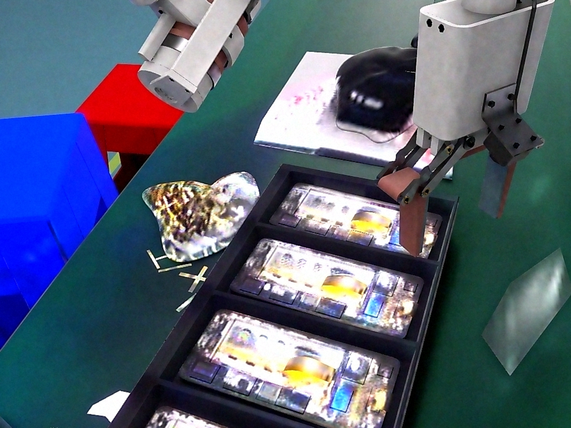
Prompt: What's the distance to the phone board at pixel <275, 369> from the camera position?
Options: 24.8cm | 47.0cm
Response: 47.0cm

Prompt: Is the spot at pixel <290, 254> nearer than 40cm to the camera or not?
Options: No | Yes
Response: No

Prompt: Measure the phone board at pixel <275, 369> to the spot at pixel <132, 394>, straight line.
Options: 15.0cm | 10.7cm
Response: 10.7cm

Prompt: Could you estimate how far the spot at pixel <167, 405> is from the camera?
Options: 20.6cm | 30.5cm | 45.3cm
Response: 45.3cm

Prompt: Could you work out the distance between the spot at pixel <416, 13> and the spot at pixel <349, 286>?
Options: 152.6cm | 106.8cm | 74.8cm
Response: 74.8cm

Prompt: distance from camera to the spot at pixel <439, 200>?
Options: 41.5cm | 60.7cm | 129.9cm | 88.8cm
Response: 60.7cm

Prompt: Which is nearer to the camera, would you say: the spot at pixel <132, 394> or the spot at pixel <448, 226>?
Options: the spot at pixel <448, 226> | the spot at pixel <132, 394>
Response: the spot at pixel <132, 394>

